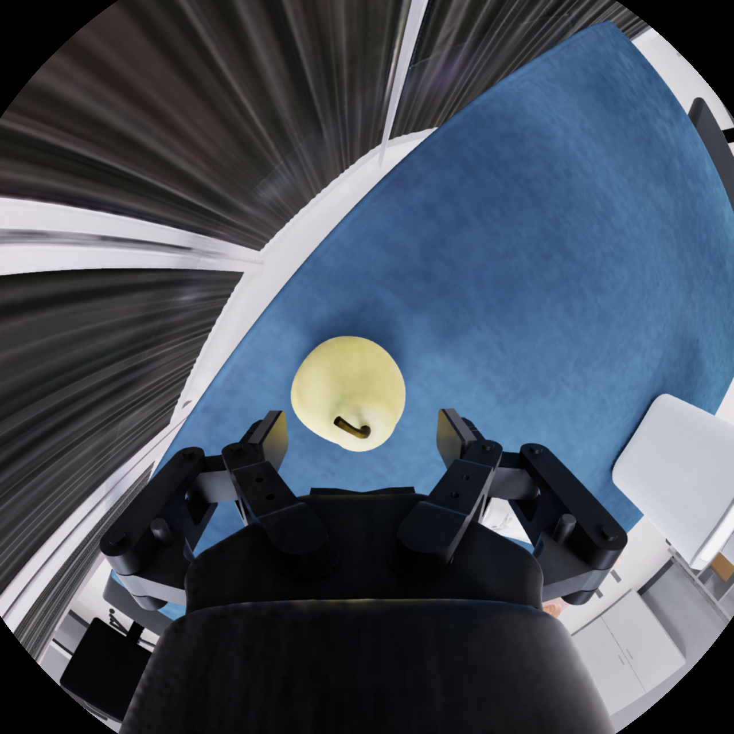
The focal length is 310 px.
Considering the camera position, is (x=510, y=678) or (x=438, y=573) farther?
(x=438, y=573)

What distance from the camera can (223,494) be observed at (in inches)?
3.88

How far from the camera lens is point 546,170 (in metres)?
0.188

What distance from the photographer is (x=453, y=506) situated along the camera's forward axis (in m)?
0.067

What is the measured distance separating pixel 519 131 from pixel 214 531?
485 millimetres

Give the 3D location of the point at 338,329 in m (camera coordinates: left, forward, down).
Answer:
(0.021, 0.219, -0.027)

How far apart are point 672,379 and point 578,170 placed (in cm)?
28.2

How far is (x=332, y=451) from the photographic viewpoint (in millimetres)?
246

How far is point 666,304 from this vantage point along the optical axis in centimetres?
22.2

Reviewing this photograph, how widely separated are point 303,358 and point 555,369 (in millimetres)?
215

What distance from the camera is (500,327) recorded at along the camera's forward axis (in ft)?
0.733

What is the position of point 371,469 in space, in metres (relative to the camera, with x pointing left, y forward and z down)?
(-0.004, 0.252, 0.088)

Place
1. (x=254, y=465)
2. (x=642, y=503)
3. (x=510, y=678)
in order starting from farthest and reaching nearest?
(x=642, y=503) → (x=254, y=465) → (x=510, y=678)

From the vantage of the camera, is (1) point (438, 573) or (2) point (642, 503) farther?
(2) point (642, 503)

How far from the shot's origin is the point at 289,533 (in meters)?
0.056

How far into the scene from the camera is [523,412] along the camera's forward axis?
245 mm

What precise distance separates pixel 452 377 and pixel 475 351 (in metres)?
0.027

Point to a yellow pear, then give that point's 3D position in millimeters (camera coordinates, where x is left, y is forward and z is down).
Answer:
(360,397), at (3, 140, 14)

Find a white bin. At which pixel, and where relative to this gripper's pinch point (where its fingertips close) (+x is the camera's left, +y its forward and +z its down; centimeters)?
(684, 501), offset (-30.6, 0.3, 9.8)
